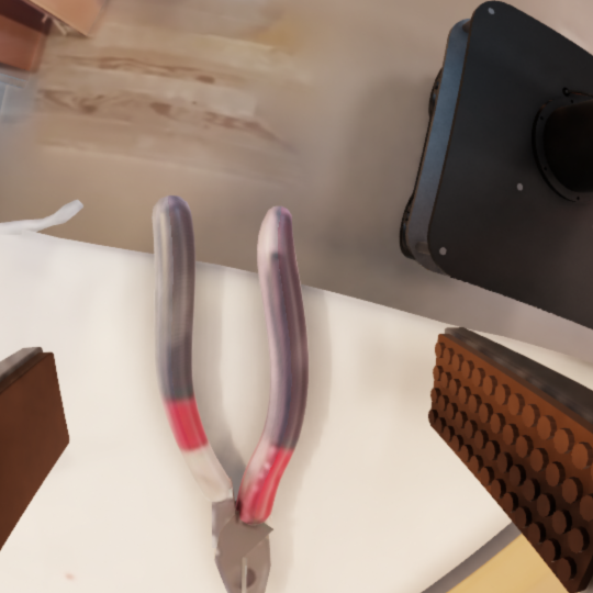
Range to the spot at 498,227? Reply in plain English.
Along the camera's viewing axis, the spot at 498,227 is 28.3 inches out.
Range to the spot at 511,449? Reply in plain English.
Along the camera's viewing axis, the spot at 511,449 is 2.4 inches out.
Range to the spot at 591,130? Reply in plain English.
Along the camera's viewing axis, the spot at 591,130 is 22.3 inches out.
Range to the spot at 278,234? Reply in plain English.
Along the camera's viewing axis, the spot at 278,234 is 5.9 inches out.
